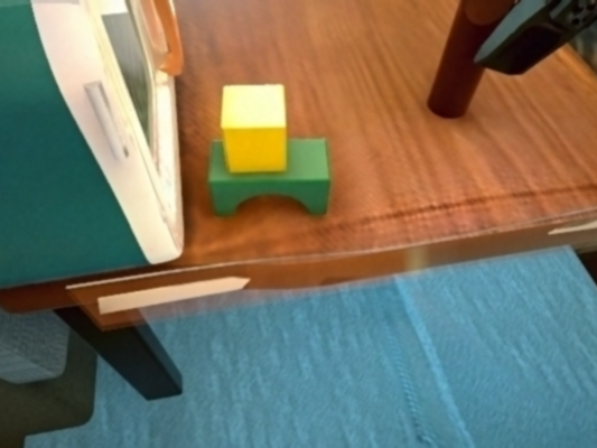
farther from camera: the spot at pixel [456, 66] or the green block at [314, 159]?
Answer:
the spot at pixel [456, 66]
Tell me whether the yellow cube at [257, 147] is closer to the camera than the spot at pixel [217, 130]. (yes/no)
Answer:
yes
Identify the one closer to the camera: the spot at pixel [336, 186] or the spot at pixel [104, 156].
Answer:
the spot at pixel [104, 156]
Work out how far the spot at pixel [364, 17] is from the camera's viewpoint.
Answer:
14.0 in
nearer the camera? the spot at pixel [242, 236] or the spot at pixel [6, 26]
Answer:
the spot at pixel [6, 26]
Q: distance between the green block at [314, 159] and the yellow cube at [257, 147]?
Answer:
1.4 in
